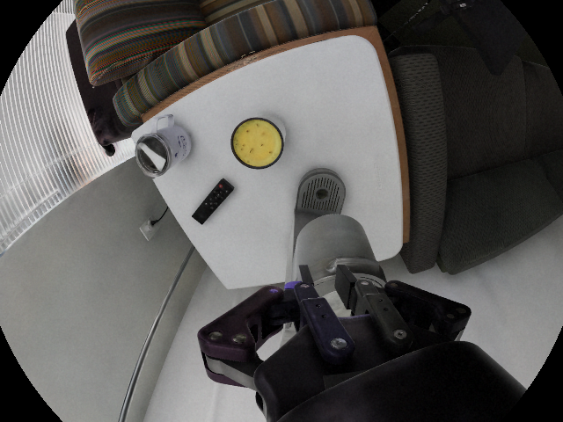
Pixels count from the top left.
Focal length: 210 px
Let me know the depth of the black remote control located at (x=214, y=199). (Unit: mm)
Looks like 496 mm.
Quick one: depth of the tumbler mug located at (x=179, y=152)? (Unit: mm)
Depth: 388 mm.
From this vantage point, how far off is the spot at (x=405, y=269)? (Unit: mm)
About 757 mm.
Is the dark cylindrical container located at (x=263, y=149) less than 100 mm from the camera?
no
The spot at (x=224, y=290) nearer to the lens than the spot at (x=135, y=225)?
no
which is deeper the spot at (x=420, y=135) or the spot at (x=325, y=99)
The spot at (x=420, y=135) is deeper.
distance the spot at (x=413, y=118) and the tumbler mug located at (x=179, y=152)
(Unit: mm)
Just about 552 mm.
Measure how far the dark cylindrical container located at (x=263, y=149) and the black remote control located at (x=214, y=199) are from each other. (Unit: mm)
roughly 215 mm
